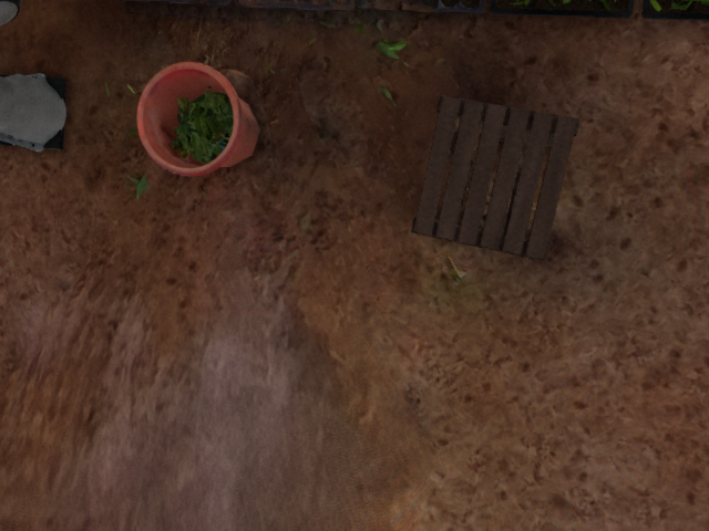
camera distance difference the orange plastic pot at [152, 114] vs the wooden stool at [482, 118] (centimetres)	17
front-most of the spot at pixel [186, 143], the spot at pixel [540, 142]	spot at pixel [540, 142]
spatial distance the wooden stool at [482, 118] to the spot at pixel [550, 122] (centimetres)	12
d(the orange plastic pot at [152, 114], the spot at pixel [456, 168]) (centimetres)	64
